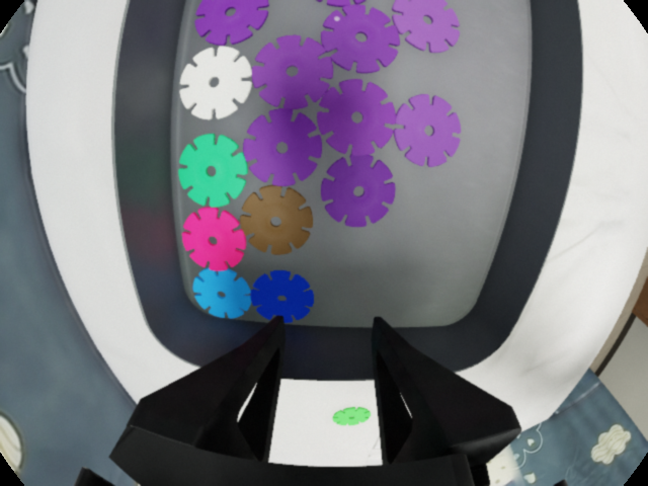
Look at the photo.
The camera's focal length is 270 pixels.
the dark grey storage tray at (508,154) observed depth	10.8 centimetres
distance from camera to the blue snowflake block at (300,284)	12.9 centimetres
distance the dark grey storage tray at (508,154) to the green snowflake block at (219,155)	13.9 centimetres
the purple snowflake block at (330,187) distance from viewpoint	11.1 centimetres
lens-to-green snowflake block at (219,155) distance	10.2 centimetres
camera-to-point (484,69) distance	9.0 centimetres
range to point (193,82)	8.8 centimetres
point (263,125) camera distance	9.8 centimetres
